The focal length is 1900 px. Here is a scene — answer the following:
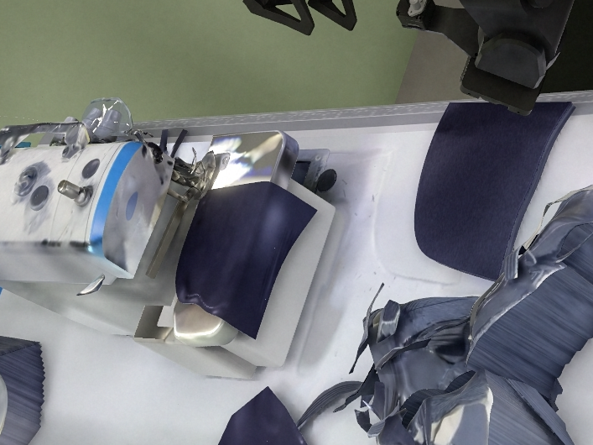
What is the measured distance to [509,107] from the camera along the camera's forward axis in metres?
1.62

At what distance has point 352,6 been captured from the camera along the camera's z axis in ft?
6.19

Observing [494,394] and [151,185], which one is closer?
[494,394]

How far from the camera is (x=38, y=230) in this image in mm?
1796

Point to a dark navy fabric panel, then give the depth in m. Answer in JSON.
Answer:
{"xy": [497, 147], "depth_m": 1.751}

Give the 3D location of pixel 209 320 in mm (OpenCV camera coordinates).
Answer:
(-81, 91, 1767)

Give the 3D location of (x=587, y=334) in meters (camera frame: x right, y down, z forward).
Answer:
(0.242, 0.093, 1.580)

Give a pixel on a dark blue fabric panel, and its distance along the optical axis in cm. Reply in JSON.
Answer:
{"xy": [248, 264], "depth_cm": 177.1}

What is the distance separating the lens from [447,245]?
1740mm

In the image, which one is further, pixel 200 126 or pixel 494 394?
pixel 200 126

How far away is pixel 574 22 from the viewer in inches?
99.47

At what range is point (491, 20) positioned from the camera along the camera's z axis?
1.52 meters

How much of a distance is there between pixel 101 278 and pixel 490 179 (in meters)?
0.37

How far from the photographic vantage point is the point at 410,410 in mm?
1608

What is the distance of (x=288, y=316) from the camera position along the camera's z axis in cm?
182.8

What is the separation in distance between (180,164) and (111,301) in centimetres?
16.2

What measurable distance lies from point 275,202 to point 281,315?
0.11 m

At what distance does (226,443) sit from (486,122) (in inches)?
15.72

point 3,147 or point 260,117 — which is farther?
point 260,117
